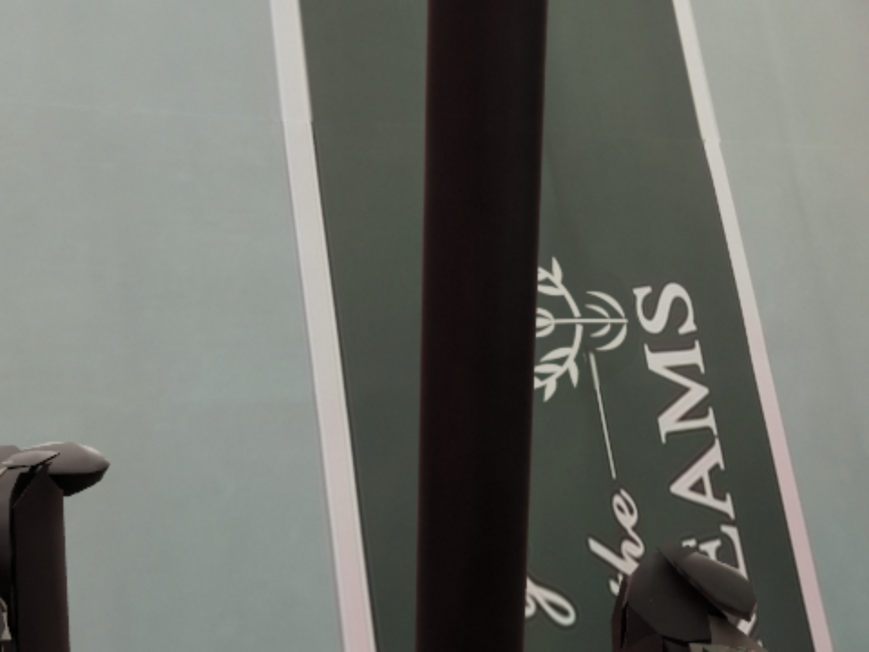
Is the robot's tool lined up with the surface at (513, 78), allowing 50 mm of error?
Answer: No
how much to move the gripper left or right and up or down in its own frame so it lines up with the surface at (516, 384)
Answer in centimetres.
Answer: The alignment correction needed for the surface at (516, 384) in the gripper frame is 3.1 cm to the right and 3.2 cm up.
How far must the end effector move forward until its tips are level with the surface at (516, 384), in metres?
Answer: It's 0.015 m.
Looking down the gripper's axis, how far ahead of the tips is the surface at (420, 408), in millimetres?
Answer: About 23 mm along the axis.
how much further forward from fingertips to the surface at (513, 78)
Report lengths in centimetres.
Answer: Roughly 1.3 cm.
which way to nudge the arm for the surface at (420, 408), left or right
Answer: Going by the photo, right.
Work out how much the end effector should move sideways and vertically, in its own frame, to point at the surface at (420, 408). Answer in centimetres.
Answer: It's 1.4 cm to the right and 2.6 cm up.
